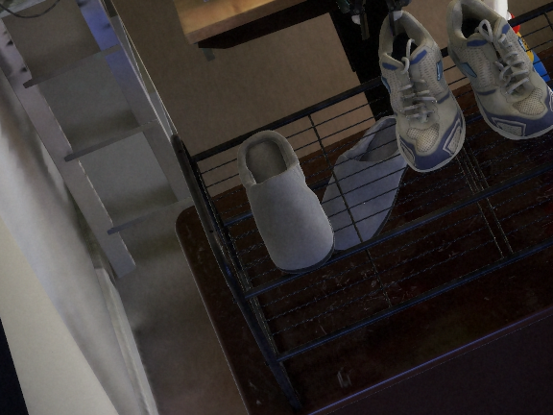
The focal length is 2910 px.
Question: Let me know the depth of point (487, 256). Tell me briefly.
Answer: Approximately 465 cm.

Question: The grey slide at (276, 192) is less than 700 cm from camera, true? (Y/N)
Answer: Y

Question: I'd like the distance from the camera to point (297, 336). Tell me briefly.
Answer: Looks like 466 cm.

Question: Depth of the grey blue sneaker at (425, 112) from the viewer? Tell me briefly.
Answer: Roughly 436 cm.

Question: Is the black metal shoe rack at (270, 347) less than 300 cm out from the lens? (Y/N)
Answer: N

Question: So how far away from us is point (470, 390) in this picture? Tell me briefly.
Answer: Close to 467 cm.

